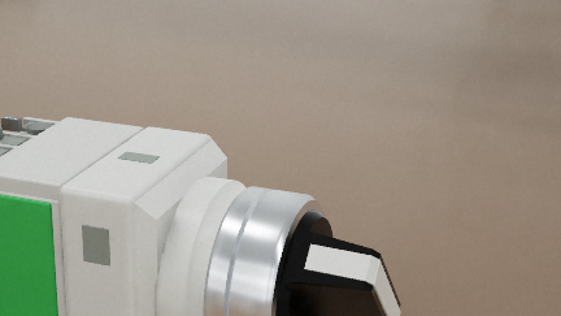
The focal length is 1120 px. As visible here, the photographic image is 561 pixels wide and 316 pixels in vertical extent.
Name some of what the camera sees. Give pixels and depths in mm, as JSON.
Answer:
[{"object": "white switch", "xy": [62, 206], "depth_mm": 165}]

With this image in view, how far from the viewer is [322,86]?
0.414 meters

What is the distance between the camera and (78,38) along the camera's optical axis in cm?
49.5

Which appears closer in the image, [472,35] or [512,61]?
[512,61]

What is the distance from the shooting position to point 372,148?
1.084 ft

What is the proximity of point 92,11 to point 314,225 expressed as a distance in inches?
16.86

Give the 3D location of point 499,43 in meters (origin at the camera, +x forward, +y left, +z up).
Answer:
(0.523, -0.101, 0.053)

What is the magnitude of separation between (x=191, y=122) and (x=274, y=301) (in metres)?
0.195

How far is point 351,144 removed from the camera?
33.4 cm

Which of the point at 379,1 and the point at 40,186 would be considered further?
the point at 379,1

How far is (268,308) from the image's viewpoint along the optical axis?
16.1cm

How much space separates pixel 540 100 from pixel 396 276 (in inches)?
7.52

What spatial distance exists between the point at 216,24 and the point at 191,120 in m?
0.201

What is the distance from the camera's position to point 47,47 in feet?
1.544

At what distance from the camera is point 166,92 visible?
0.393m

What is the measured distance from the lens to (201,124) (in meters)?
0.351

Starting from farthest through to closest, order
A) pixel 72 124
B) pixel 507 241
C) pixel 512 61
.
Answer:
pixel 512 61 → pixel 507 241 → pixel 72 124

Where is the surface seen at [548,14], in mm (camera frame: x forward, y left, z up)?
(623, -147, 78)
